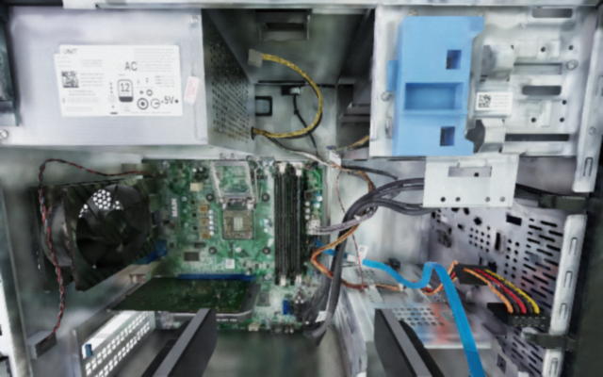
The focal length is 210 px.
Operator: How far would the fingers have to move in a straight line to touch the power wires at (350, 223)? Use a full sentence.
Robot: From the end effector fingertips to the power wires at (350, 223) it is 137 mm.
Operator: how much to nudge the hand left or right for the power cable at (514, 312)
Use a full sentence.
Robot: To be in line with the power cable at (514, 312), the fingertips should slide 127 mm right.
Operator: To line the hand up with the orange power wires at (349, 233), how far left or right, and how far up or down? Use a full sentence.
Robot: The in-plane displacement between the gripper axis and the orange power wires at (349, 233) amounts to 57 mm right and 4 mm up.
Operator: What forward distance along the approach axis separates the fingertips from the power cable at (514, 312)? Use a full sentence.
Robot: The approach-axis offset between the TCP and the power cable at (514, 312) is 8 mm.
